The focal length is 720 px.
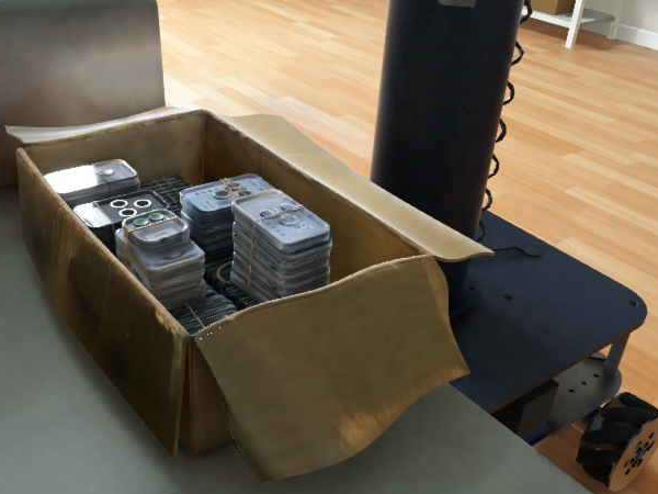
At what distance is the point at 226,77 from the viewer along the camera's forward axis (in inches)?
105.41

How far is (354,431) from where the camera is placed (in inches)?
20.97

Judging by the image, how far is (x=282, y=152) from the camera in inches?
31.45

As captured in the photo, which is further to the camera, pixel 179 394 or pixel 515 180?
pixel 515 180

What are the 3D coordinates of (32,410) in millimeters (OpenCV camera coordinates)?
(-250, 137, 600)

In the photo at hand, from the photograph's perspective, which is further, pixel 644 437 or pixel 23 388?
pixel 644 437

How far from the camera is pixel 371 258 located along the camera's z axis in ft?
2.201

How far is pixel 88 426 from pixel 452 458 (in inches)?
11.85

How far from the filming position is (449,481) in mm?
567

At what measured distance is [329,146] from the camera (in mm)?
2184

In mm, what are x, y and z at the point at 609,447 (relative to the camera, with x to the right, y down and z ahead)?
(417, 298, 1069)

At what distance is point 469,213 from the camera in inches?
36.56

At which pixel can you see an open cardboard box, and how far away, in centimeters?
(359, 336), 55.8 centimeters

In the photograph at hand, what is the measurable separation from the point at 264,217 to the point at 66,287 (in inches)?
7.77

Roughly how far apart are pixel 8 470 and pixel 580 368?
2.886 feet

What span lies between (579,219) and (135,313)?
1.566 metres

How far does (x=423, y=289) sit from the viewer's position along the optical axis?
604 mm

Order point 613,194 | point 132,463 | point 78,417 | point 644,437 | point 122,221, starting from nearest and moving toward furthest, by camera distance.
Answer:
point 132,463 → point 78,417 → point 122,221 → point 644,437 → point 613,194
